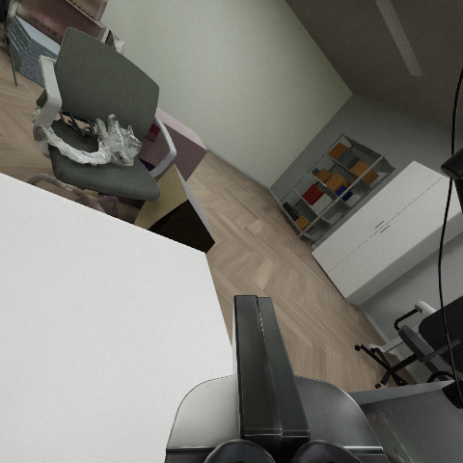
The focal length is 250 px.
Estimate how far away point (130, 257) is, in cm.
36.8
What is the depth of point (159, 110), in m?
1.720
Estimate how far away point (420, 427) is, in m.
0.382
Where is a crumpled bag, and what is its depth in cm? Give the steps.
Position in the image: (118, 143)
Endpoints: (108, 139), (137, 139)
Apparent size = 137 - 108 = 29 px
True size ~ 13.5 cm
Distance = focal length * true size / apparent size = 250 * 13.5 / 29 = 116.4 cm
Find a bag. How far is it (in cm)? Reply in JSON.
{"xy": [103, 149], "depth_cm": 109.0}
